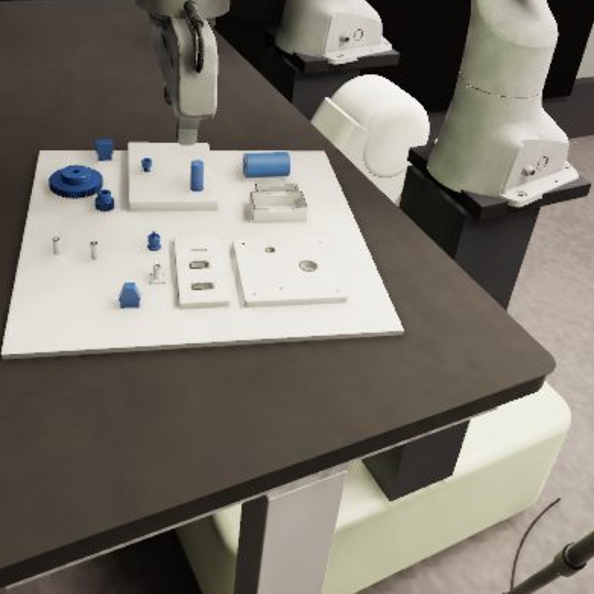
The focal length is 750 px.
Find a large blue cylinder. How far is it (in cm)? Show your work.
Location: (255, 161)
Endpoints: (243, 164), (290, 164)
Apparent span = 290 − 243 = 47 px
Real span ≈ 6.1 cm
Distance = focal length × real span / apparent span = 750 × 6.1 / 47 = 97.3 cm
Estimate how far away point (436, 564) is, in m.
1.606
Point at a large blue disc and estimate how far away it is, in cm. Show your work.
Location: (76, 173)
Endpoints: (48, 181), (102, 181)
Apparent span = 102 − 48 = 54 px
Real span ≈ 6.3 cm
Distance = focal length × real span / apparent span = 750 × 6.3 / 54 = 87.5 cm
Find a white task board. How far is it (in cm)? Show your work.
Location: (290, 248)
Endpoints: (19, 254), (361, 233)
Apparent span = √((361 − 19)² + (254 − 233)²) = 343 px
Real span ≈ 38.5 cm
Distance = focal length × real span / apparent span = 750 × 38.5 / 343 = 84.2 cm
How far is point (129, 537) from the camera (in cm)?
56.8
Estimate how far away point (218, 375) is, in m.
0.691
